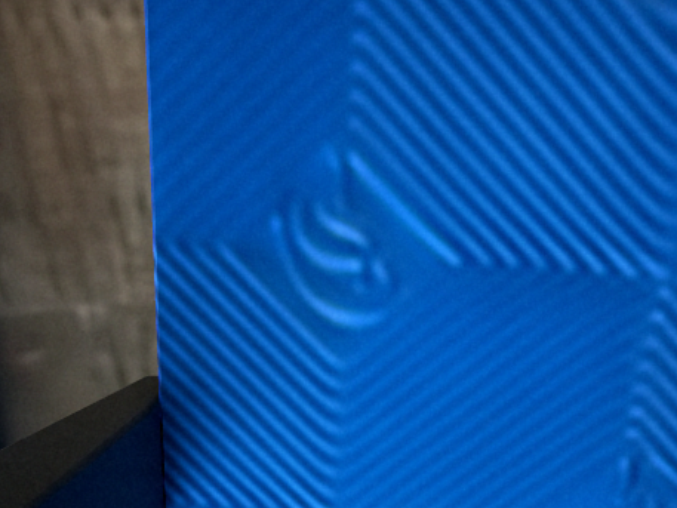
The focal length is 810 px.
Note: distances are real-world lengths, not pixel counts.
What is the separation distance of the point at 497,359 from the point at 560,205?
0.062ft

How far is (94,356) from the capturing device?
15.7 centimetres

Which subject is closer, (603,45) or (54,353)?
(603,45)

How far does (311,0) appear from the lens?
81mm

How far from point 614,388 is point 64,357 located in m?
0.107

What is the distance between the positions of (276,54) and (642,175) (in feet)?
0.131

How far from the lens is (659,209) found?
8.5 centimetres

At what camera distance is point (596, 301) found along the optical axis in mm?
89

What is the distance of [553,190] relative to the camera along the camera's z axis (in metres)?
0.085

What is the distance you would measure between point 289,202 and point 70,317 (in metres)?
0.083

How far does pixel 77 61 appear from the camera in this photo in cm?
13.9

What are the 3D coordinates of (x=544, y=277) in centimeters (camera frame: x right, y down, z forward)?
(2.2, 0.3, 8.9)

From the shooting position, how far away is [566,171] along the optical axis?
0.085 metres

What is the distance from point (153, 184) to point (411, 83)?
3.0cm

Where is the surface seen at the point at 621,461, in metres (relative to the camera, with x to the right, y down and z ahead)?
(0.033, 0.024, 0.095)

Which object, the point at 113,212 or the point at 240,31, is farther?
the point at 113,212

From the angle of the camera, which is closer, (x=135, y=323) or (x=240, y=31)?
(x=240, y=31)

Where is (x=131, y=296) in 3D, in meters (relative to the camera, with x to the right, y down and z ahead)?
(-0.039, 0.008, 0.153)

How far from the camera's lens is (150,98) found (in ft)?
0.281

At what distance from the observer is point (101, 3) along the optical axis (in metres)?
0.136
